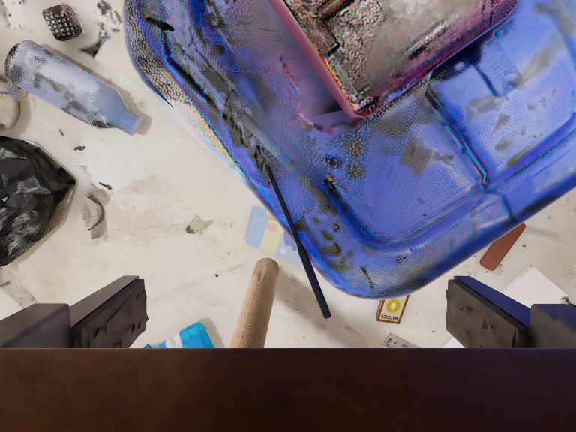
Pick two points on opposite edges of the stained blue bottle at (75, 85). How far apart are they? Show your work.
True size ≈ 5.8 cm
Opposite edges: (62, 110), (84, 70)
Size in the image = sqrt((84 - 62)^2 + (110 - 70)^2) = 46 px
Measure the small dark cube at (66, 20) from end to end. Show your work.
True size ≈ 3.8 cm
Opposite edges: (50, 29), (77, 15)
Size in the image = sqrt((77 - 50)^2 + (29 - 15)^2) = 30 px
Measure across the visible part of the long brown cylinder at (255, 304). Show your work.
True size ≈ 3.5 cm
Opposite edges: (243, 300), (271, 309)
Size in the image = sqrt((271 - 243)^2 + (309 - 300)^2) = 29 px
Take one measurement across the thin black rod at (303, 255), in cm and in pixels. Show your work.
True size ≈ 10.1 cm
Opposite edges: (267, 164), (328, 317)
Size in the image = sqrt((328 - 267)^2 + (317 - 164)^2) = 165 px
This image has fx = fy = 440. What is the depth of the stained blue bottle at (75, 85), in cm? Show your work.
Distance from the camera = focal length * true size / size in the image = 440 * 5.8 / 46 = 55.5 cm
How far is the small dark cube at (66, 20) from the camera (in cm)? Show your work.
Distance from the camera = focal length * true size / size in the image = 440 * 3.8 / 30 = 55.7 cm
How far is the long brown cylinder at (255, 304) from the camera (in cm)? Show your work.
Distance from the camera = focal length * true size / size in the image = 440 * 3.5 / 29 = 53.1 cm
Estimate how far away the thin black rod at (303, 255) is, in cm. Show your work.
Distance from the camera = focal length * true size / size in the image = 440 * 10.1 / 165 = 26.9 cm
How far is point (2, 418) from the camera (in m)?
0.03
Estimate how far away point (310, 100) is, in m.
0.24
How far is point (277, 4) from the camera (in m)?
0.20
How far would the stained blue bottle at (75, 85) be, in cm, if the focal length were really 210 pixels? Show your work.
Distance from the camera = focal length * true size / size in the image = 210 * 5.8 / 46 = 26.5 cm
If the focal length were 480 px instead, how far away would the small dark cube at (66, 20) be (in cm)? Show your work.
Distance from the camera = focal length * true size / size in the image = 480 * 3.8 / 30 = 60.8 cm
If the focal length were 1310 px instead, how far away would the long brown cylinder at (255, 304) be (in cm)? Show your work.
Distance from the camera = focal length * true size / size in the image = 1310 * 3.5 / 29 = 158.1 cm
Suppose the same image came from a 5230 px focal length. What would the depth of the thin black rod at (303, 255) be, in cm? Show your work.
Distance from the camera = focal length * true size / size in the image = 5230 * 10.1 / 165 = 320.1 cm
